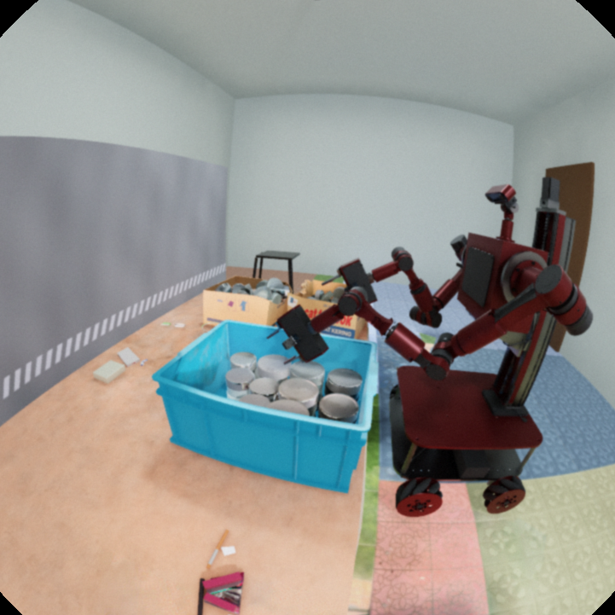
The z-distance from the camera to the cream rectangular block at pixel (113, 372) is 962 mm.
Looking at the spot at pixel (305, 455) and the spot at pixel (488, 248), what sits nearer the lens is the spot at pixel (305, 455).
From the lens, the spot at pixel (339, 481) is about 619 mm away.
Checking the round cap at pixel (296, 391) against the spot at pixel (356, 322), the one with less depth is the round cap at pixel (296, 391).
